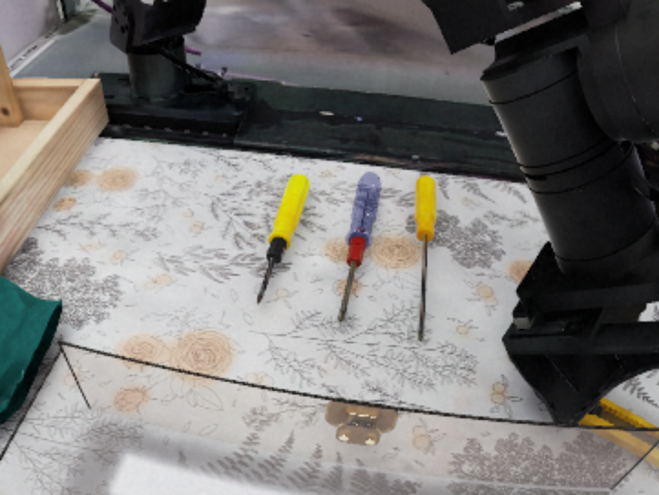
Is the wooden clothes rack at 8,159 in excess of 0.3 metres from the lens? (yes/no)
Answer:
yes
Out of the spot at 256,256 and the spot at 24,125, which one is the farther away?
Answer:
the spot at 24,125
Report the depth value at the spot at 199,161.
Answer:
0.543 metres
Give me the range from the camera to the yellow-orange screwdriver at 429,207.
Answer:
0.479 metres
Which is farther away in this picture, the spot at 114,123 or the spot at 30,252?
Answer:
the spot at 114,123
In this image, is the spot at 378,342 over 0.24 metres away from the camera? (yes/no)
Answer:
yes
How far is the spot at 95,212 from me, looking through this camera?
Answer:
0.484 metres
